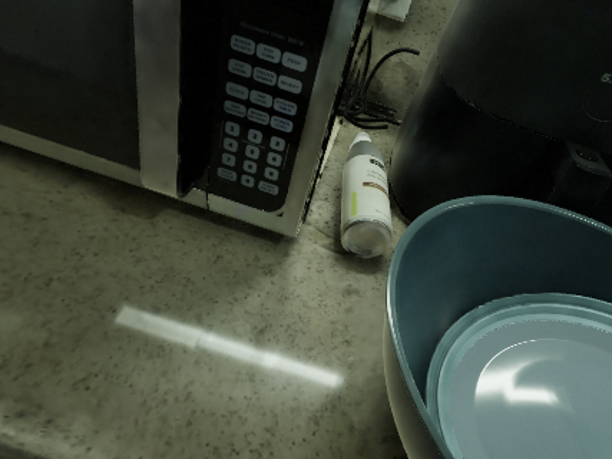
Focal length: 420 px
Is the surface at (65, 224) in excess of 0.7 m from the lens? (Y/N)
N
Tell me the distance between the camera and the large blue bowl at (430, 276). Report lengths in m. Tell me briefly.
Around 0.347 m.
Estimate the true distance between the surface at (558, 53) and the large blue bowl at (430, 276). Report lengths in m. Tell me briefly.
0.213 m or so.
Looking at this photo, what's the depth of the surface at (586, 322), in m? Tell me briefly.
0.357 m from the camera.
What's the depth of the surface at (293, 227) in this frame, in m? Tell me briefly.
About 0.397 m.
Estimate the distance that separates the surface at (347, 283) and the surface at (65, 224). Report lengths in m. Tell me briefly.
It's about 0.265 m.
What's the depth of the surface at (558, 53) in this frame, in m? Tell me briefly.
Maybe 0.347 m.
